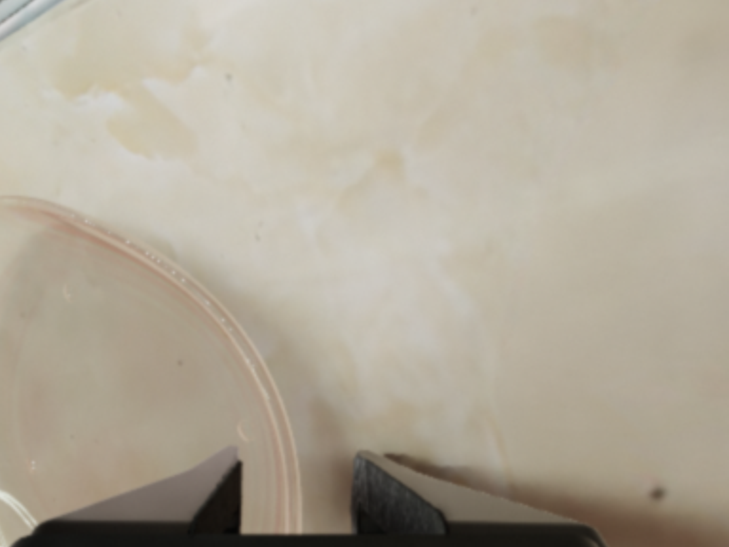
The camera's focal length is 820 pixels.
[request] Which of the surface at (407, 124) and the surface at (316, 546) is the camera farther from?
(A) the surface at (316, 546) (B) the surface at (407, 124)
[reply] B
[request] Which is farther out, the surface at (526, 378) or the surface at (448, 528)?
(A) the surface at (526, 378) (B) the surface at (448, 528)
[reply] A
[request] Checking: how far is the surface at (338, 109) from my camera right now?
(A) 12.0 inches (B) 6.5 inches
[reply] B
